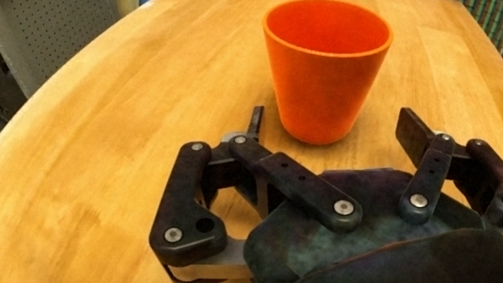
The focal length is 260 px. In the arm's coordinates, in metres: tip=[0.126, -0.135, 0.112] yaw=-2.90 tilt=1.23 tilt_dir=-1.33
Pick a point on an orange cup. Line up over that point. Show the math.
Orange cup: at (347, 38)
Going straight down, the gripper lands at: (326, 135)
Error right in the picture ~ 0.014 m
Error up in the picture ~ 0.046 m
Picture right, in the arm's axes = (cos(yaw), sin(yaw)) = (cos(-2.90), sin(-2.90)) = (-0.971, -0.239)
Picture up, in the arm's axes = (-sin(yaw), cos(yaw)) = (0.239, -0.971)
Move = error right * picture right + error up * picture up = 0.014 * (-0.971, -0.239) + 0.046 * (0.239, -0.971) = (-0.003, -0.048) m
New position = tip + move = (0.126, -0.135) + (-0.003, -0.048) = (0.123, -0.183) m
Distance to move = sqrt((-0.003)**2 + (-0.048)**2) = 0.048 m
Lined up before moving (within 0.02 m)? 0.048 >= 0.02, so no
